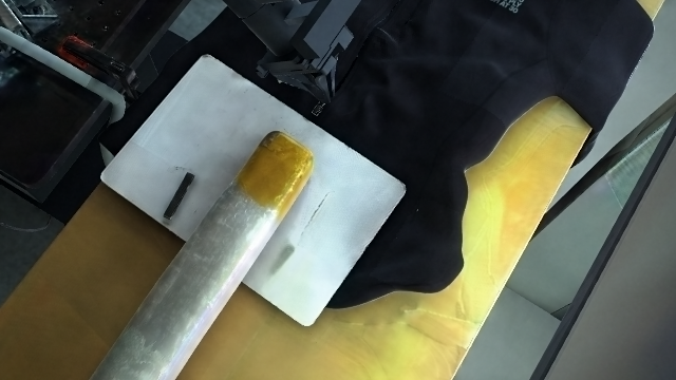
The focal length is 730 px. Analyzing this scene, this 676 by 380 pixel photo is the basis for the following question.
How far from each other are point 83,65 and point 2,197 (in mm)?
859

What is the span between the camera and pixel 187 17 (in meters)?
1.73

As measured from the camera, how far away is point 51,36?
85.8 centimetres

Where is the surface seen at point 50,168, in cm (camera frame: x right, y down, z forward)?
(-32.3, -2.4, 81.7)

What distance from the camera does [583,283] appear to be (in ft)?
2.12

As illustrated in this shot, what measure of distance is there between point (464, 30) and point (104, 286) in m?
0.53

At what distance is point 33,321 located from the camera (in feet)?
2.62

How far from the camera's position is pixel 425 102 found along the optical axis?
2.854 feet

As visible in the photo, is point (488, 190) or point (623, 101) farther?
point (623, 101)

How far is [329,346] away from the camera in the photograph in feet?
2.62

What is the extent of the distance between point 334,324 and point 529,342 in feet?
2.64

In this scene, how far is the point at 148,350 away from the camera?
2.350 feet

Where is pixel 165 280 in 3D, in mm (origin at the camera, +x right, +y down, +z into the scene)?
(-176, 92, 740)

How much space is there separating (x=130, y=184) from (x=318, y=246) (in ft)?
0.74

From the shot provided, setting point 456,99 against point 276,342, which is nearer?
point 276,342

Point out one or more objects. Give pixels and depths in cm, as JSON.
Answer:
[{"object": "small black bar", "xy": [174, 206], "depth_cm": 81.9}, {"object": "long grey roll", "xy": [251, 213], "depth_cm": 76.1}]

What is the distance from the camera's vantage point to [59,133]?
83.0 cm

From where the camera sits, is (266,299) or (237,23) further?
(237,23)
